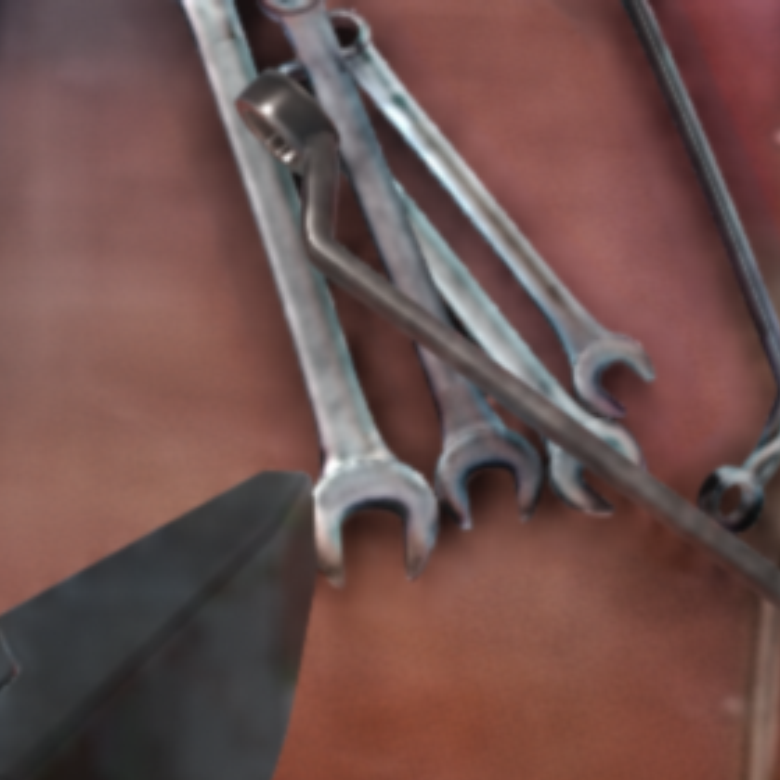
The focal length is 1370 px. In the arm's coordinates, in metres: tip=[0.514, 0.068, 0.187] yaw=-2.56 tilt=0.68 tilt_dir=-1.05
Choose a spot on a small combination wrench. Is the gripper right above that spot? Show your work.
Small combination wrench: at (578, 327)
Spot straight below the gripper: (543, 674)
Error right in the picture ≈ 0.005 m
Error up in the picture ≈ 0.080 m
Picture right, in the arm's axes = (cos(yaw), sin(yaw)) = (cos(-2.56), sin(-2.56)) = (-0.836, -0.549)
Picture up, in the arm's axes = (-sin(yaw), cos(yaw)) = (0.549, -0.836)
Move = error right · picture right + error up · picture up = 0.005 · (-0.836, -0.549) + 0.080 · (0.549, -0.836) = (0.040, -0.070) m
Target = tip + move = (0.514, 0.068) + (0.040, -0.070) = (0.554, -0.002) m
Length of the move = √(0.040² + (-0.070)²) = 0.081 m
Lined up (within 0.02 m)? 0.081 ≥ 0.02, so no
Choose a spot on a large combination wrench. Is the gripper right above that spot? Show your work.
Large combination wrench: at (321, 344)
Spot straight below the gripper: (543, 674)
Error right in the picture ≈ -0.055 m
Error up in the picture ≈ 0.072 m
Picture right, in the arm's axes = (cos(yaw), sin(yaw)) = (cos(-2.56), sin(-2.56)) = (-0.836, -0.549)
Picture up, in the arm's axes = (-sin(yaw), cos(yaw)) = (0.549, -0.836)
Move = error right · picture right + error up · picture up = -0.055 · (-0.836, -0.549) + 0.072 · (0.549, -0.836) = (0.086, -0.030) m
Target = tip + move = (0.514, 0.068) + (0.086, -0.030) = (0.600, 0.038) m
Length of the move = √(0.086² + (-0.030)²) = 0.091 m
Lined up (within 0.02 m)? 0.091 ≥ 0.02, so no
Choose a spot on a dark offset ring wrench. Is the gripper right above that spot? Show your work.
Dark offset ring wrench: at (293, 110)
Spot straight below the gripper: (543, 674)
Error right in the picture ≈ -0.062 m
Error up in the picture ≈ 0.119 m
Picture right, in the arm's axes = (cos(yaw), sin(yaw)) = (cos(-2.56), sin(-2.56)) = (-0.836, -0.549)
Picture up, in the arm's axes = (-sin(yaw), cos(yaw)) = (0.549, -0.836)
Move = error right · picture right + error up · picture up = -0.062 · (-0.836, -0.549) + 0.119 · (0.549, -0.836) = (0.117, -0.065) m
Target = tip + move = (0.514, 0.068) + (0.117, -0.065) = (0.631, 0.003) m
Length of the move = √(0.117² + (-0.065)²) = 0.134 m
Lined up (within 0.02 m)? 0.134 ≥ 0.02, so no
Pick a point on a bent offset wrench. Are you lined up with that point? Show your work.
Bent offset wrench: at (650, 40)
Spot straight below the gripper: (543, 674)
Error right in the picture ≈ 0.019 m
Error up in the picture ≈ 0.153 m
Picture right, in the arm's axes = (cos(yaw), sin(yaw)) = (cos(-2.56), sin(-2.56)) = (-0.836, -0.549)
Picture up, in the arm's axes = (-sin(yaw), cos(yaw)) = (0.549, -0.836)
Move = error right · picture right + error up · picture up = 0.019 · (-0.836, -0.549) + 0.153 · (0.549, -0.836) = (0.068, -0.138) m
Target = tip + move = (0.514, 0.068) + (0.068, -0.138) = (0.582, -0.070) m
Length of the move = √(0.068² + (-0.138)²) = 0.154 m
Lined up (within 0.02 m)? 0.154 ≥ 0.02, so no
